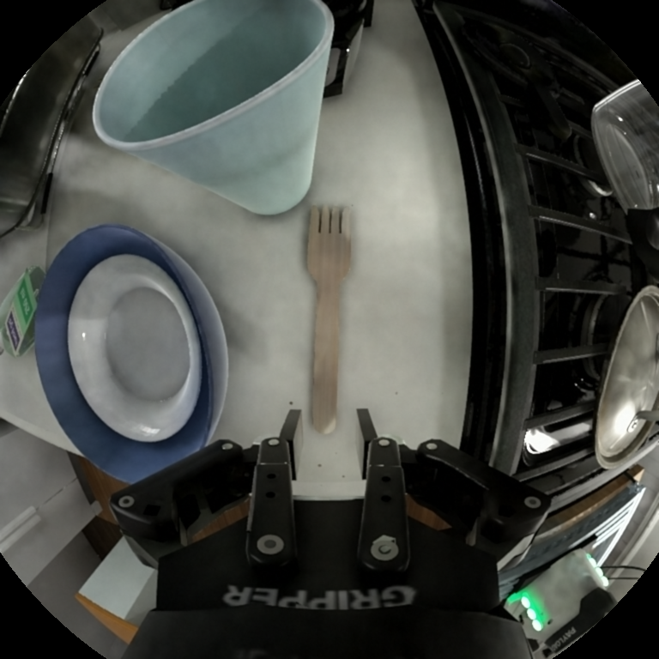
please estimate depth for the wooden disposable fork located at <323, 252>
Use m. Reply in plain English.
The wooden disposable fork located at <323, 252> is at a depth of 0.177 m.
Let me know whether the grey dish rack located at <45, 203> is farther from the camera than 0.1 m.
Yep.
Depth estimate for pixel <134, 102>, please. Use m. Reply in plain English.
Measured from the camera, pixel <134, 102> is 0.065 m away.
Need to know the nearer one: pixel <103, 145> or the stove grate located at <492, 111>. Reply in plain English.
Between pixel <103, 145> and the stove grate located at <492, 111>, the one closer to the camera is the stove grate located at <492, 111>.
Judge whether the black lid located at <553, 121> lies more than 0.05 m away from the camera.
Yep.
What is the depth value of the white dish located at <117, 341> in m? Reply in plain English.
The distance between the lens and the white dish located at <117, 341> is 0.181 m.
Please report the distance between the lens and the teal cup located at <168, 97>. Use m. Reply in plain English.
The distance from the camera to the teal cup located at <168, 97> is 0.080 m.
